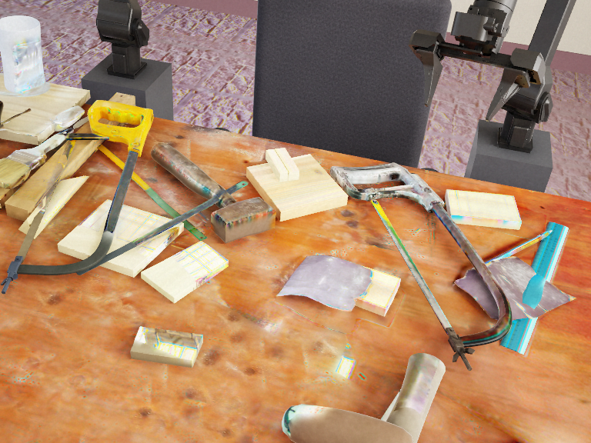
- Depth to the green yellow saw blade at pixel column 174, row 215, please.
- Relative to the camera, the green yellow saw blade at pixel column 174, row 215 sits at a depth of 1092 mm.
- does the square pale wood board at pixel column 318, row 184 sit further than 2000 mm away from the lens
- No.
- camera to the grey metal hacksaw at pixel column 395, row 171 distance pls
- The photo places the grey metal hacksaw at pixel column 395, row 171 at a depth of 1197 mm.
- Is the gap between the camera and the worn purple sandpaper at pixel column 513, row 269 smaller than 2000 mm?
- Yes.
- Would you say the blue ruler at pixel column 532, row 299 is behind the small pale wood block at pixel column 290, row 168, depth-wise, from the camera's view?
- No.
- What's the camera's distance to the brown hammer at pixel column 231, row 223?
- By my estimate, the brown hammer at pixel column 231, row 223 is 1026 mm from the camera.
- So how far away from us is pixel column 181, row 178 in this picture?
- Pixel column 181, row 178 appears at a camera distance of 1133 mm.
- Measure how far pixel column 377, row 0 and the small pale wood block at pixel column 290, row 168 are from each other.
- distance from pixel column 377, row 0 to the small pale wood block at pixel column 290, row 168 is roughly 579 mm
